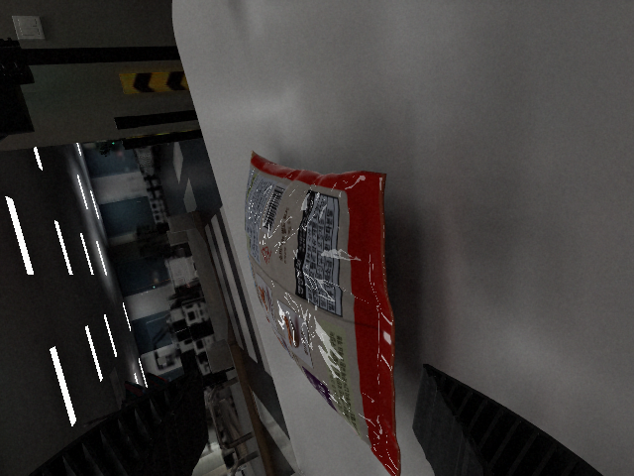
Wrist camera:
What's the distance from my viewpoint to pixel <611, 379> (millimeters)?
Roughly 109 millimeters from the viewpoint.
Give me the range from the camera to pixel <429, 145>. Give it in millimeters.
Depth: 149 millimeters.
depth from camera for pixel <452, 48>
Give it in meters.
It's roughly 0.127 meters from the lens.
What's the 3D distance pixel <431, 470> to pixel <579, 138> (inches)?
Just about 8.3 inches.
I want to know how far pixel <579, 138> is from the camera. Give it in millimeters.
I'd estimate 100 millimeters.
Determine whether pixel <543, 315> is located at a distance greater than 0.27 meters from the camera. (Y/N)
N
